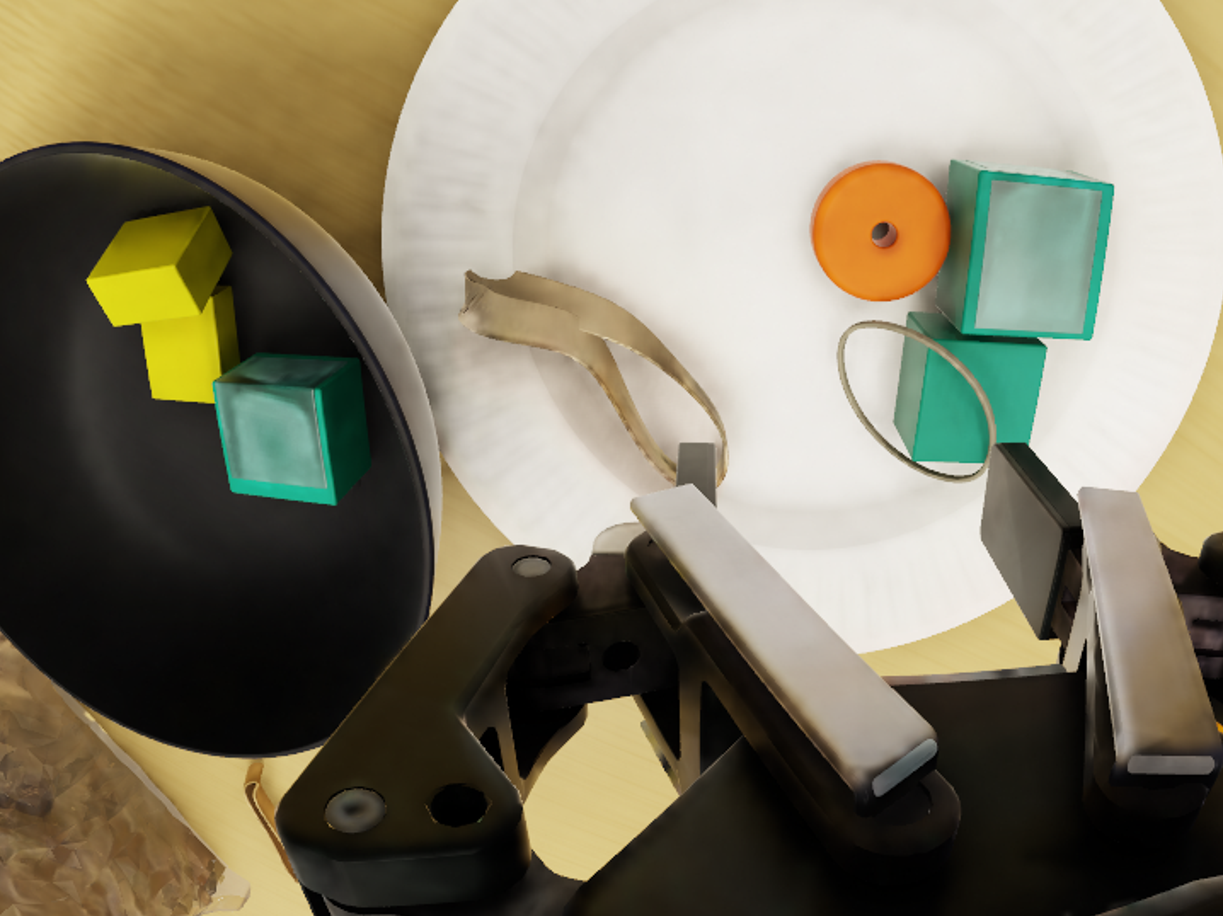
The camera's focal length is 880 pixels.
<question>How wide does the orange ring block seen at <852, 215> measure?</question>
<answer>3.6 cm</answer>
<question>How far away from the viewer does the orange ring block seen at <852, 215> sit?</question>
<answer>21.4 cm</answer>
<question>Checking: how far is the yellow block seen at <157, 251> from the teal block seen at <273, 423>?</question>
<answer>5.5 cm</answer>
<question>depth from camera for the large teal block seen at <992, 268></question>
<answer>20.2 cm</answer>
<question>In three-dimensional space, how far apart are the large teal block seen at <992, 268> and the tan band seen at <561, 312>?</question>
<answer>10.7 cm</answer>
